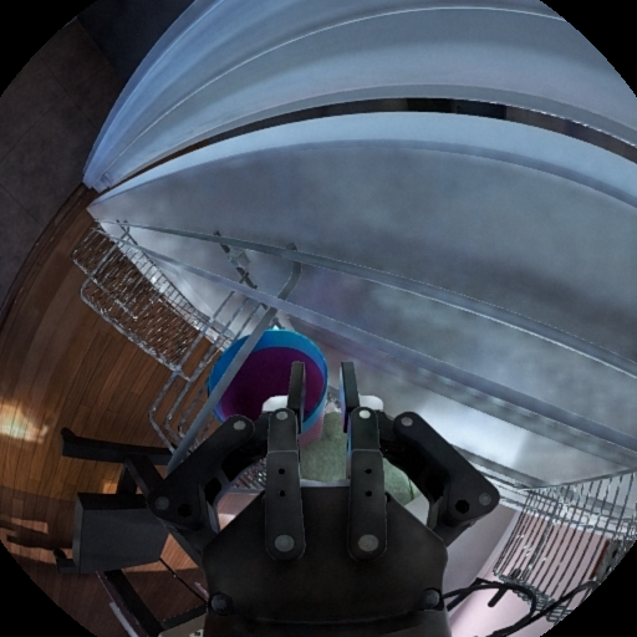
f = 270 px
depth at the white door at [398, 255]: 8.6 cm
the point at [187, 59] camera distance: 8.7 cm
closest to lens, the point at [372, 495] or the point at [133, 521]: the point at [372, 495]
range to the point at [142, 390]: 86.4 cm
